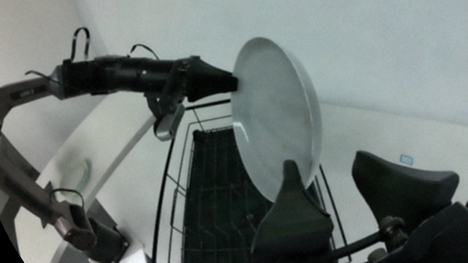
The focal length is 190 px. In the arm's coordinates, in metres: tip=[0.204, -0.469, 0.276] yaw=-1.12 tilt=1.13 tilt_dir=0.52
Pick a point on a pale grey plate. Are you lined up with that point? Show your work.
Pale grey plate: at (283, 114)
Spot straight below the gripper: (306, 235)
Offset right in the picture ~ -0.019 m
Offset up in the picture ~ 0.080 m
Picture right, in the arm's axes = (cos(yaw), sin(yaw)) = (cos(-1.12), sin(-1.12)) = (0.436, -0.900)
Picture up, in the arm's axes = (-sin(yaw), cos(yaw)) = (0.900, 0.436)
Move = offset right * picture right + offset up * picture up = -0.019 * (0.436, -0.900) + 0.080 * (0.900, 0.436) = (0.064, 0.052) m
Goal = tip + move = (0.204, -0.469) + (0.064, 0.052) = (0.268, -0.417) m
Distance to move = sqrt(0.064**2 + 0.052**2) = 0.082 m
Lined up (within 0.02 m)? 0.082 >= 0.02, so no
